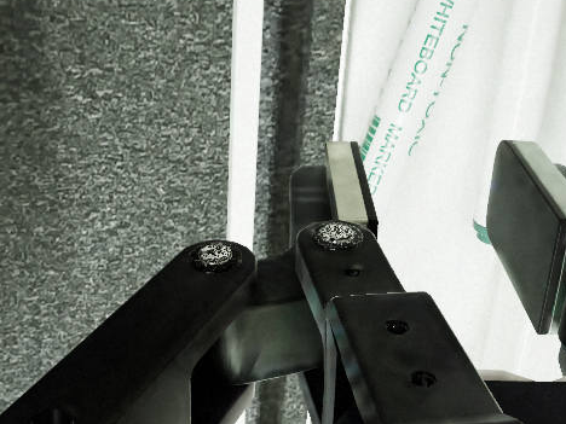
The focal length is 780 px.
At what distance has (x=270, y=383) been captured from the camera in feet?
3.845

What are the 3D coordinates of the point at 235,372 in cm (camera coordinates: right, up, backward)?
(-0.7, -2.4, -11.6)

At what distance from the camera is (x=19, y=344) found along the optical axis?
1022mm

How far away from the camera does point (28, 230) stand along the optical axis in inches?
37.51

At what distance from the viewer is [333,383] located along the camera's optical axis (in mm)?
97

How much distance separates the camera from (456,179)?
28.7 cm

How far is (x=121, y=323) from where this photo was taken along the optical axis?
9.9cm

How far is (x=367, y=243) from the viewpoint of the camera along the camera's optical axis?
11.7 centimetres

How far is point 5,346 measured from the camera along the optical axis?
101.6cm

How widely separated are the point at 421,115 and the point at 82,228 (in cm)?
78.5

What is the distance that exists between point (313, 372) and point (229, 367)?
1.4cm

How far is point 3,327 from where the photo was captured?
1.003 m

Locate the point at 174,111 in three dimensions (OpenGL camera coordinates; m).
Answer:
(-0.132, 0.122, -0.939)

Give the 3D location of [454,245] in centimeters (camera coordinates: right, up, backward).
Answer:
(6.5, -1.3, -30.1)
